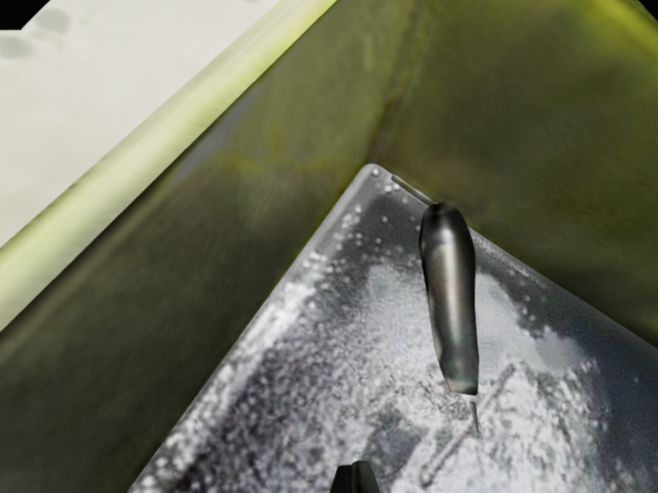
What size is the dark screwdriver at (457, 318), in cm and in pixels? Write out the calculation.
Real size ≈ 13.1 cm
Edge pixels: (440, 203), (469, 394)
Size in pixels = sqrt((469 - 440)^2 + (394 - 203)^2) = 193 px
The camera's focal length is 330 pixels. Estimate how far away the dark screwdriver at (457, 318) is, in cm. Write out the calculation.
Depth = focal length * real size / size in pixels = 330 * 13.1 / 193 = 22.4 cm
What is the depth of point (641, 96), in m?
0.138
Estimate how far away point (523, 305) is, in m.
0.246
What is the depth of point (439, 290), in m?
0.220
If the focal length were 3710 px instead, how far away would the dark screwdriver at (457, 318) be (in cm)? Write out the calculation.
Depth = focal length * real size / size in pixels = 3710 * 13.1 / 193 = 251.8 cm
